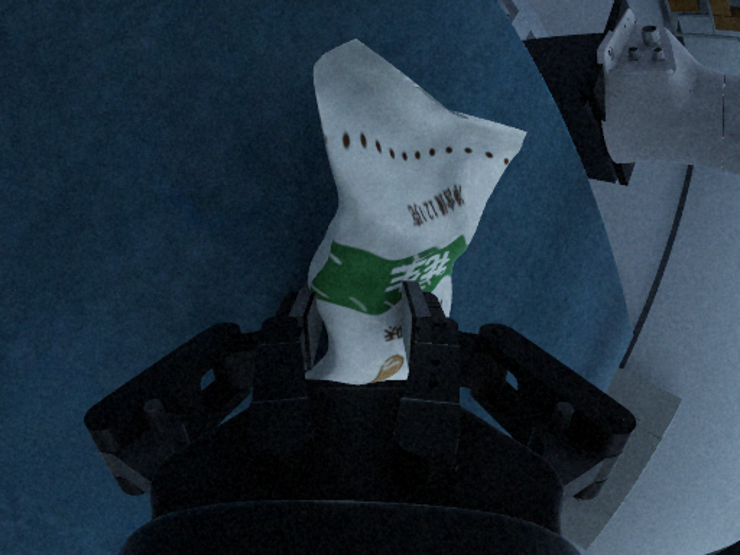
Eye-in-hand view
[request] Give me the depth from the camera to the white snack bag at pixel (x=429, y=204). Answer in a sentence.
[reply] The white snack bag at pixel (x=429, y=204) sits about 144 mm away.
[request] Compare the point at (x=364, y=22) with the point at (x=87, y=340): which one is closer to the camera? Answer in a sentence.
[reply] The closer one is the point at (x=87, y=340).
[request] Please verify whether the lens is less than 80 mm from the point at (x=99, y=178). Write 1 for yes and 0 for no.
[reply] 0
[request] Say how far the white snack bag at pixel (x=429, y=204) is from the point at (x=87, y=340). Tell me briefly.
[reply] Around 173 mm.
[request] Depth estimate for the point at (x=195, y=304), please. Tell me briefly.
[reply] Maybe 174 mm.
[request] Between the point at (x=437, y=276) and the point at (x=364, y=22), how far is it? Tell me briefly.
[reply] ~146 mm
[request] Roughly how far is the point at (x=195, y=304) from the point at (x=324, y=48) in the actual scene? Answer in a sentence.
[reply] I'd say 147 mm.
